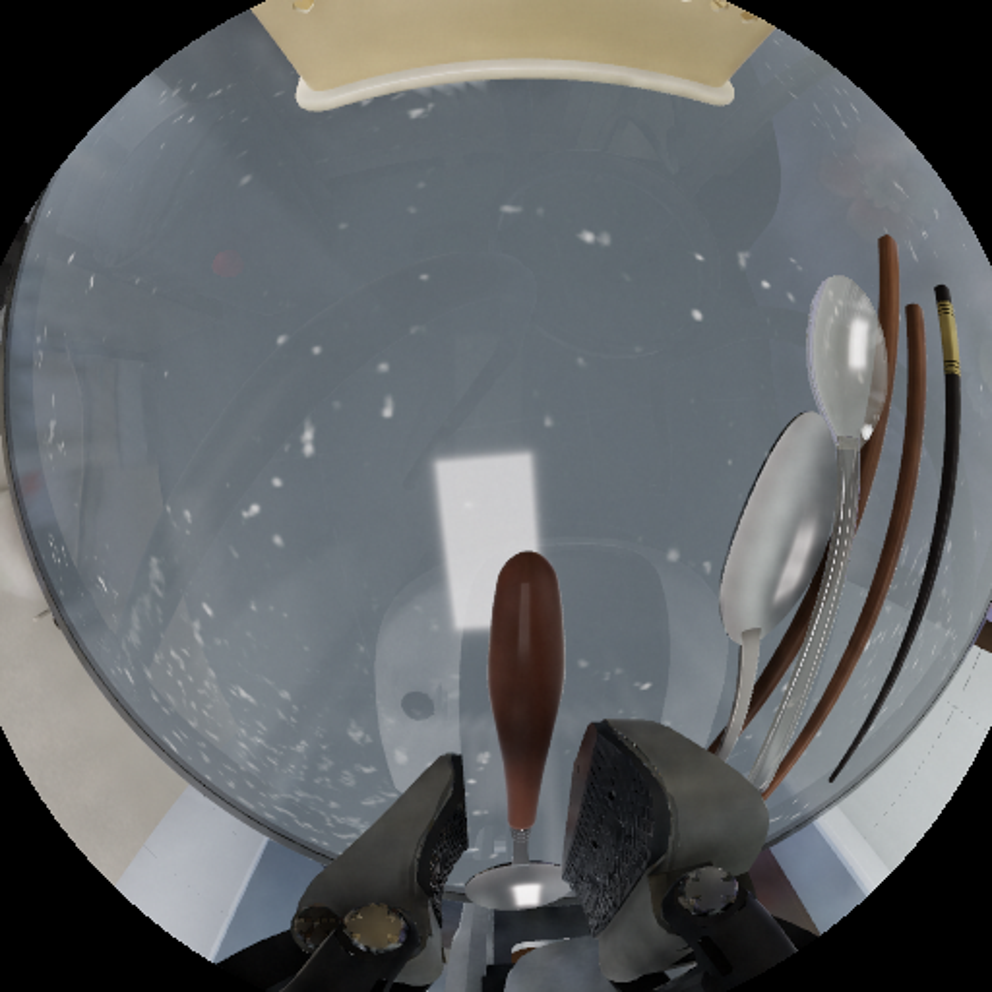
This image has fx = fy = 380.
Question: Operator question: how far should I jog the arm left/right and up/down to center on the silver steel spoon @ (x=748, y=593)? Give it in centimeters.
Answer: right 5.9; up 3.8

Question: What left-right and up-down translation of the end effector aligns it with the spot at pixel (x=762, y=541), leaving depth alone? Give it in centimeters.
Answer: right 6.0; up 5.2

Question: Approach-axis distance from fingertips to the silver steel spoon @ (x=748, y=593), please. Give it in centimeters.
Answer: 0.8

